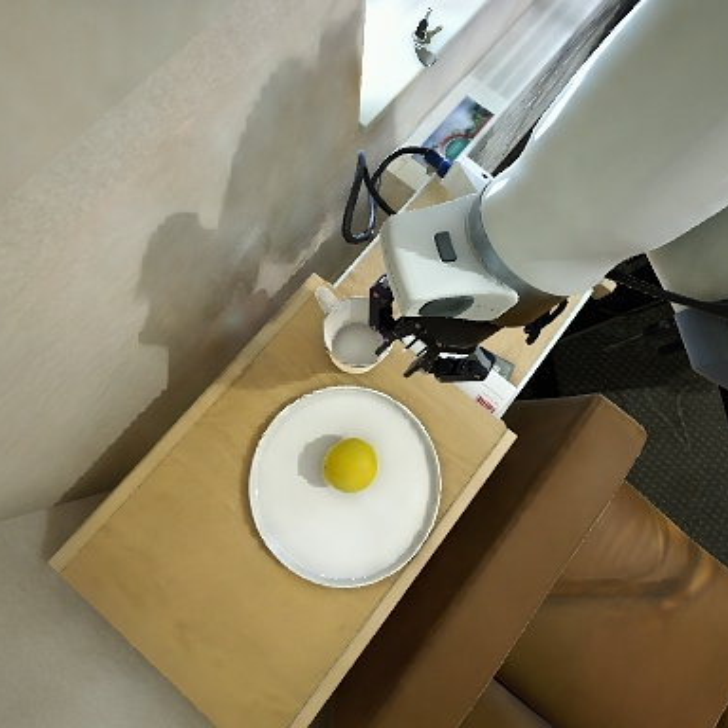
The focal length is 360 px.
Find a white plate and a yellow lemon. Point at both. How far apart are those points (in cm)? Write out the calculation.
White plate: at (306, 522), depth ≈ 50.6 cm
Yellow lemon: at (355, 473), depth ≈ 46.1 cm
Gap in the image plane ≈ 10.8 cm
Depth gap = 50.6 − 46.1 = 4.5 cm
Straight-line distance = √(gap in the image plane² + depth gap²) = √(10.8² + 4.5²) = 11.7 cm
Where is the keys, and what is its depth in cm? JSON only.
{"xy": [423, 35], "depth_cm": 60.3}
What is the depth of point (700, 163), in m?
0.130
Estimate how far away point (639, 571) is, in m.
0.754
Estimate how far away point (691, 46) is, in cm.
11.6
